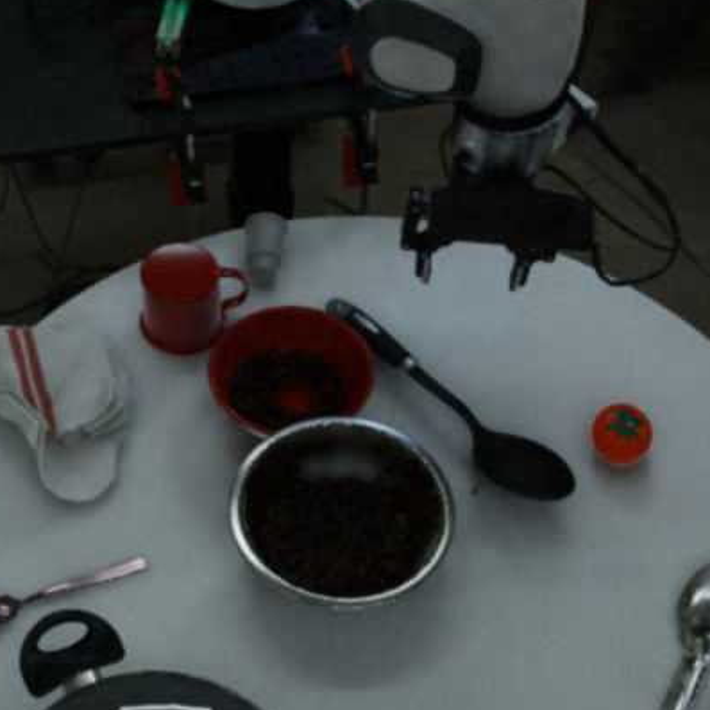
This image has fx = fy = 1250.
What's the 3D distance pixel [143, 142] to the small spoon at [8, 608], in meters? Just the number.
0.52

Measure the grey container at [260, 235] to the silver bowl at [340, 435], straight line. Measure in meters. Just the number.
0.29

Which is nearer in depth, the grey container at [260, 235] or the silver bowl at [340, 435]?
silver bowl

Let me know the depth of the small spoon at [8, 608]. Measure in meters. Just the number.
1.09

